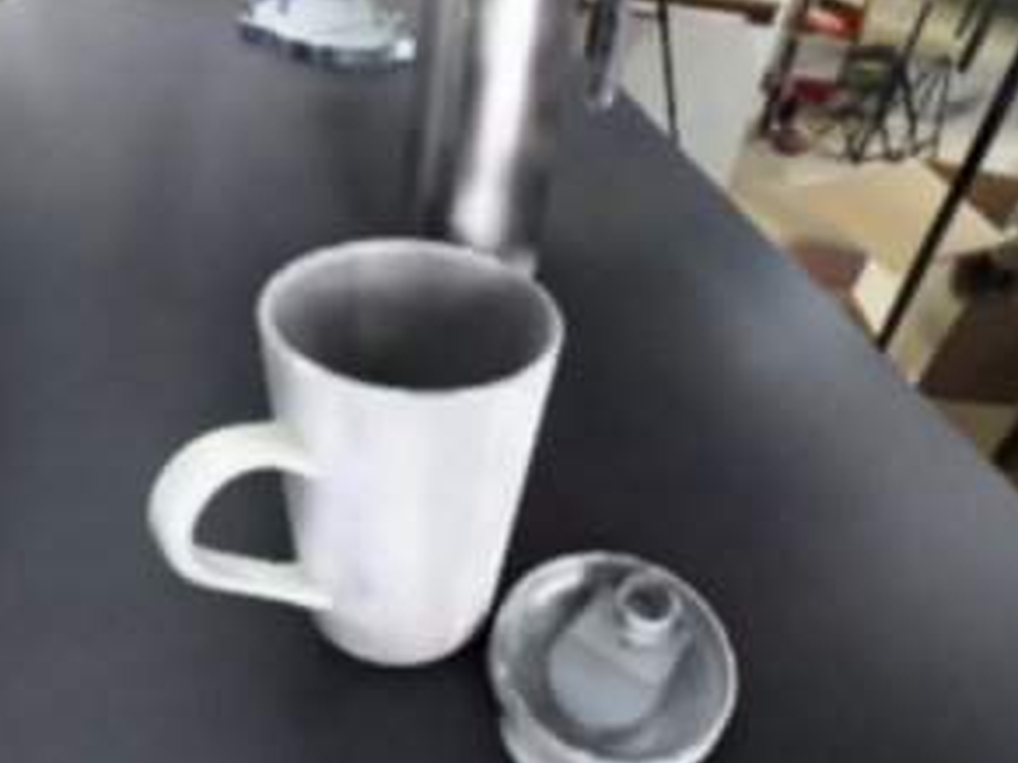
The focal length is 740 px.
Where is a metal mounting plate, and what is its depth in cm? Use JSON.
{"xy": [355, 43], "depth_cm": 80.4}
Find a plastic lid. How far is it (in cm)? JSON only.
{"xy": [631, 652], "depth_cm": 27.2}
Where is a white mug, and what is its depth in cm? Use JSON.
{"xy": [428, 355], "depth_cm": 26.5}
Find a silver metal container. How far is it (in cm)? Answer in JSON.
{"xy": [509, 68], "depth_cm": 39.3}
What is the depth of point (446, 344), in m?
0.26
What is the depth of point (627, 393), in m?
0.42
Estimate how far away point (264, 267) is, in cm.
45.8
